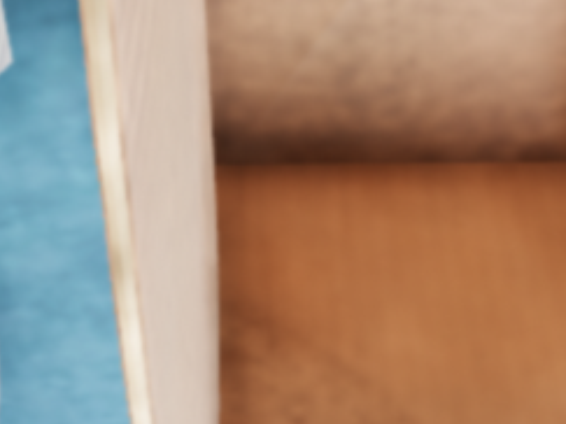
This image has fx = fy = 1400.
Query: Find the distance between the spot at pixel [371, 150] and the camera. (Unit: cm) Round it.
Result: 34 centimeters
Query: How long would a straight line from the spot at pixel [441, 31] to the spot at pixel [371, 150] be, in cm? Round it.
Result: 4 centimeters
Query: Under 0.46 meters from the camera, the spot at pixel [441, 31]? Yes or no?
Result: Yes
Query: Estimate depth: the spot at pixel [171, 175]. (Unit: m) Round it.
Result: 0.18 meters
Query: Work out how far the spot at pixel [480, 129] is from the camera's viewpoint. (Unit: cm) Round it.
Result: 34 centimeters
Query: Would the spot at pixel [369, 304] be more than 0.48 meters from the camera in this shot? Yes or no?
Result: No
